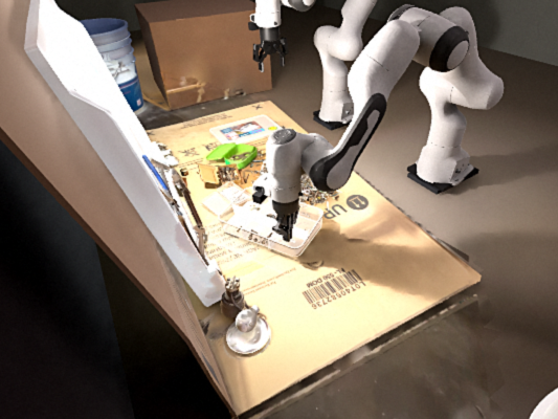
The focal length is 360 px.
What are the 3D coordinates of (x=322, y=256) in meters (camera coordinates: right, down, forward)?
(0.129, 0.137, 1.061)

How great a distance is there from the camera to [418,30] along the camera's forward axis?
2.722ft

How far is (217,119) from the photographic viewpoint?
5.876 feet

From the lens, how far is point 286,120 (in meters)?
1.756

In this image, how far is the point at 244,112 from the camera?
6.053ft

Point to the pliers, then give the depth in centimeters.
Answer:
[176,204], 116.9 centimeters

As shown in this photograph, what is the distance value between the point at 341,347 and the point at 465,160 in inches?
34.02

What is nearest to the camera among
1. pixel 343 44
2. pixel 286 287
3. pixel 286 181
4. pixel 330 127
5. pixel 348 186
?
pixel 286 181

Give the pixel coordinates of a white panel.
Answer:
(119,139)

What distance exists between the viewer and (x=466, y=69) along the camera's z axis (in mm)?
988

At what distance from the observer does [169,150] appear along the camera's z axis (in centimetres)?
153.5

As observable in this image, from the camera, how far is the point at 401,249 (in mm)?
1059

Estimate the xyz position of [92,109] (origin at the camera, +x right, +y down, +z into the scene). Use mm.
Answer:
(-281, -151, 563)

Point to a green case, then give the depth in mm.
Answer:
(229,149), 1486 mm

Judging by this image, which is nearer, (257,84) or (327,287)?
(327,287)

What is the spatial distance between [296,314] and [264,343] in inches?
4.32

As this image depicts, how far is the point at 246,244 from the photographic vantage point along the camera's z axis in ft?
3.639

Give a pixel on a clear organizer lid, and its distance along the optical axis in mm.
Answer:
(258, 124), 1732 mm

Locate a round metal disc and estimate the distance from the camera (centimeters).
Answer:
[260,331], 87.8 centimeters

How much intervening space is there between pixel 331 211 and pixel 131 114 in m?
0.747

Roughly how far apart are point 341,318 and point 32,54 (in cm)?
78.4

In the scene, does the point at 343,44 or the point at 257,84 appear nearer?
the point at 343,44
